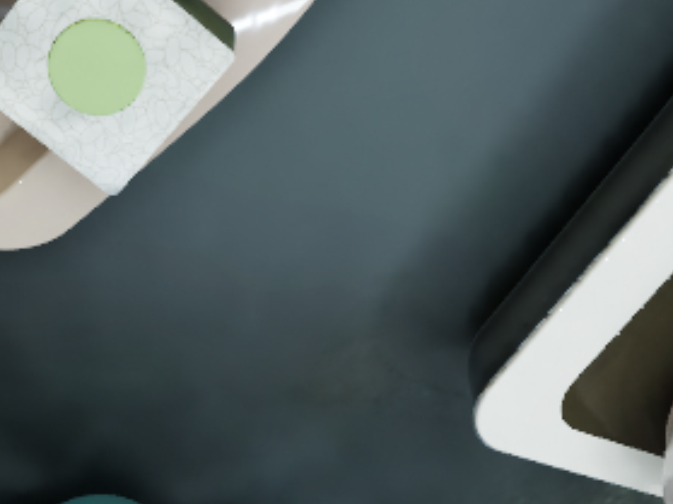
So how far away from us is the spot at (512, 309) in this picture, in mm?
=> The depth is 267 millimeters.
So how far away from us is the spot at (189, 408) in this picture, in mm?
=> The depth is 285 millimeters.
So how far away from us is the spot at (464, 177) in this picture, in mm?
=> The depth is 262 millimeters.
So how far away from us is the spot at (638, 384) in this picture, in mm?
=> The depth is 275 millimeters.
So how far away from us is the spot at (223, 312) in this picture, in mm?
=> The depth is 267 millimeters.
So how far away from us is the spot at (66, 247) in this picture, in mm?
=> The depth is 241 millimeters.
